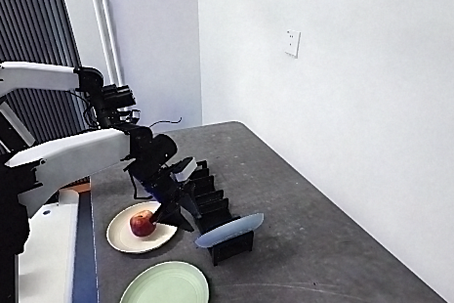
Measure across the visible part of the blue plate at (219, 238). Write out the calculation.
Real size ≈ 18.2 cm
Opposite edges: (196, 244), (263, 217)
Apparent size = sqrt((263 - 196)^2 + (244 - 217)^2) = 72 px
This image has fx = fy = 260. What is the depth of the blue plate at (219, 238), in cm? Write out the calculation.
Depth = focal length * real size / apparent size = 260 * 18.2 / 72 = 65.7 cm
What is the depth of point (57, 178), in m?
0.374
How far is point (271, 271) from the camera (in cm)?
71.0
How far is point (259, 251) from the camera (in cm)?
76.1
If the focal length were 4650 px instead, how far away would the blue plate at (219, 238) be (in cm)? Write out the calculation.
Depth = focal length * real size / apparent size = 4650 * 18.2 / 72 = 1175.4 cm
